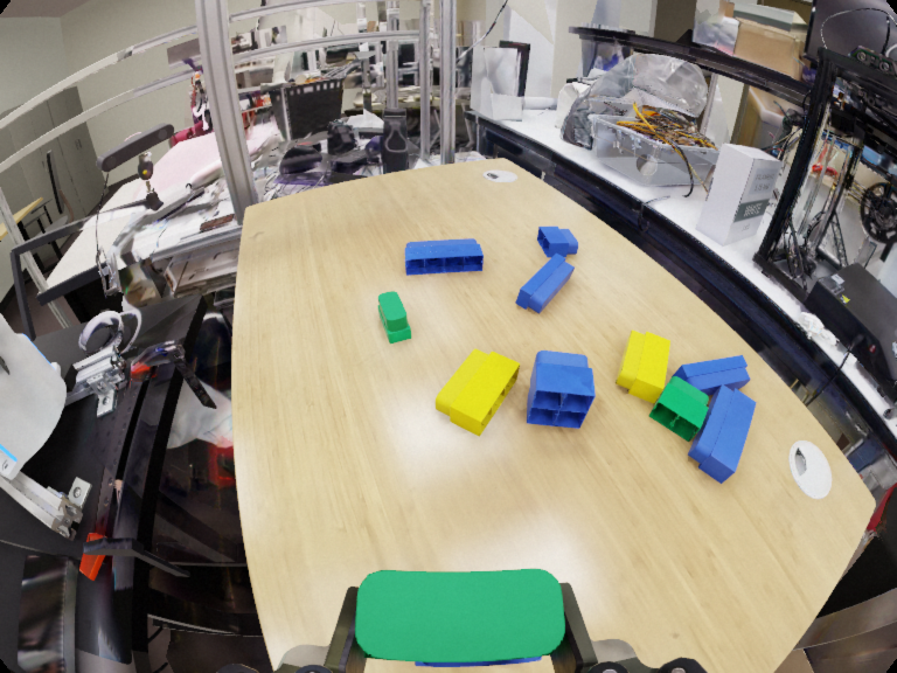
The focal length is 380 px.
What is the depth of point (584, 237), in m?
0.713
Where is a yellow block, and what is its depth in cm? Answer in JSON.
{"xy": [467, 408], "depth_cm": 39.3}
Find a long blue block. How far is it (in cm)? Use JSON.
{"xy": [553, 270], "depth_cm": 57.2}
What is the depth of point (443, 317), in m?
0.542
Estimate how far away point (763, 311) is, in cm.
54.0
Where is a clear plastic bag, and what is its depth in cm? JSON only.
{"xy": [651, 69], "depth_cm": 64.5}
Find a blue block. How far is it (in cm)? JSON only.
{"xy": [731, 376], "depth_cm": 41.7}
